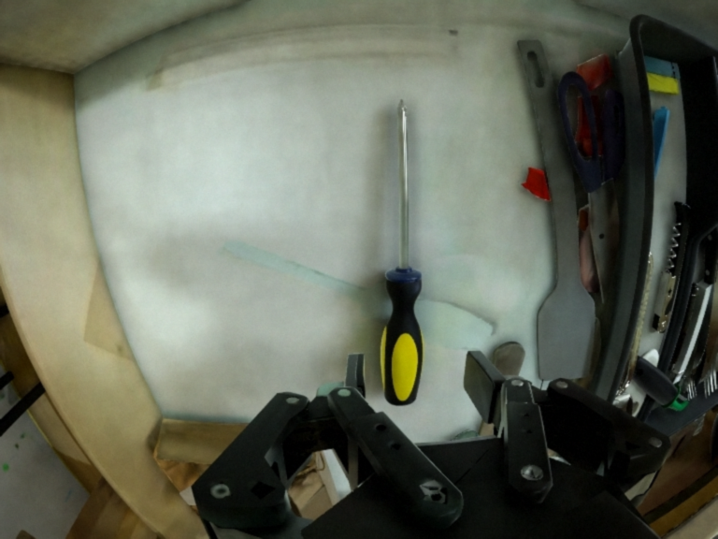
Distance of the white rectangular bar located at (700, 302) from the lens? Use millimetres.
approx. 202 millimetres
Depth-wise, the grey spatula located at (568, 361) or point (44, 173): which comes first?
point (44, 173)
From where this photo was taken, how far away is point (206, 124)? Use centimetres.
approx. 18.0 centimetres
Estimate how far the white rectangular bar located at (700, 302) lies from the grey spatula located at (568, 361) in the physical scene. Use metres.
approx. 0.175 metres
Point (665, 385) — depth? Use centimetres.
approx. 22.1 centimetres
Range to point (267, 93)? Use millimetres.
approx. 175 millimetres
